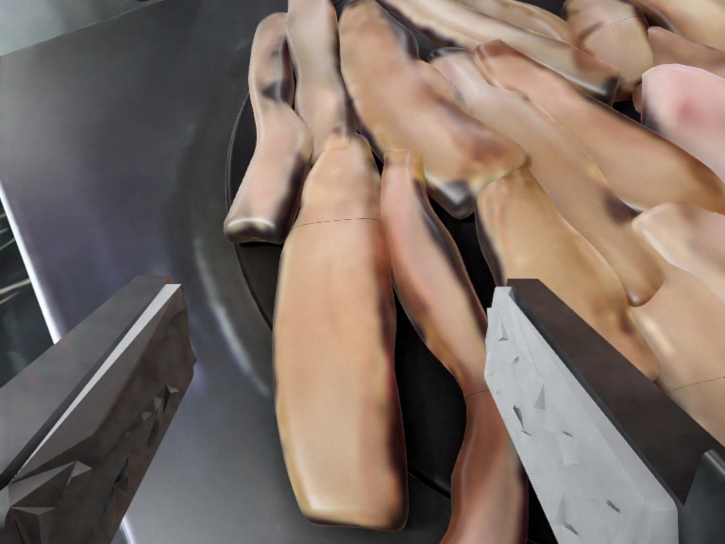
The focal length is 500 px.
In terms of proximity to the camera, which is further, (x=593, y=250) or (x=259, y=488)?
(x=593, y=250)

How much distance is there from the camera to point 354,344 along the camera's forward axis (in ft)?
0.467

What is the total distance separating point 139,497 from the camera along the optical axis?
136 mm

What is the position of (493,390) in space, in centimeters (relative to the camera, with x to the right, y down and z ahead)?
(1.8, 1.6, 6.9)

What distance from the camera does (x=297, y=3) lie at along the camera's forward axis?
0.241m

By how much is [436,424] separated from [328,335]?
0.040m

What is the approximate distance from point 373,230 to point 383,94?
65 millimetres

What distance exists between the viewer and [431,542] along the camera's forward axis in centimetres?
12.8

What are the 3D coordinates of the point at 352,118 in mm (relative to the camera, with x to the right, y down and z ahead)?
(-4, -61, 198)

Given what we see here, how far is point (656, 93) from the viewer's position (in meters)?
0.184

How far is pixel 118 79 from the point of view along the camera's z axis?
0.237 m

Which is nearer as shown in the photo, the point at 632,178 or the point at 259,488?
the point at 259,488

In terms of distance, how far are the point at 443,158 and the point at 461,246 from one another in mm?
33

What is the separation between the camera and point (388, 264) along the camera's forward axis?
160 millimetres

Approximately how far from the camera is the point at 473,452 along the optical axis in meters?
0.123

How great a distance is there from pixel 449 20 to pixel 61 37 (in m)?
0.197

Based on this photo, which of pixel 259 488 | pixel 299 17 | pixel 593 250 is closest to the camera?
pixel 259 488
